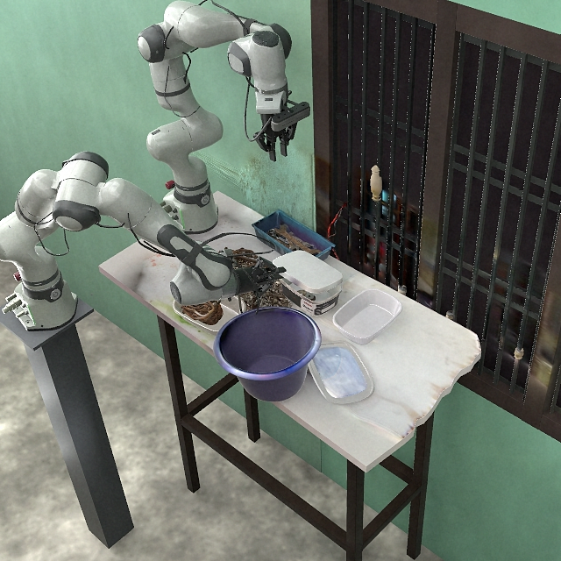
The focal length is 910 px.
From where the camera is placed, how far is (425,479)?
3192mm

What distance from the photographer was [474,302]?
271.2cm

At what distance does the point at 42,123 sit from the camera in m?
4.026

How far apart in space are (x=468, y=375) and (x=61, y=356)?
50.68 inches

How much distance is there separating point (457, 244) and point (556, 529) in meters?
1.008

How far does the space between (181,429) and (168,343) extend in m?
0.469

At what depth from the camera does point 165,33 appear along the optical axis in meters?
2.625

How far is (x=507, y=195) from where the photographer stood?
2371 mm

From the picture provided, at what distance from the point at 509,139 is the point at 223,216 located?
1166 mm

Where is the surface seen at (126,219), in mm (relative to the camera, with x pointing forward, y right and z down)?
(2326, -395, -157)

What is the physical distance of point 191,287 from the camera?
2528 millimetres

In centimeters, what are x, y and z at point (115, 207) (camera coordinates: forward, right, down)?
(229.9, -42.0, -18.6)

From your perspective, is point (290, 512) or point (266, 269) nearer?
point (266, 269)

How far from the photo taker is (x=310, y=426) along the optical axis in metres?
2.454

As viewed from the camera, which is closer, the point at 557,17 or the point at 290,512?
the point at 557,17

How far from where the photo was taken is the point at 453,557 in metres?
3.419

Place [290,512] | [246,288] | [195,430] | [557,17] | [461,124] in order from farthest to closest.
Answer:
1. [290,512]
2. [195,430]
3. [246,288]
4. [461,124]
5. [557,17]
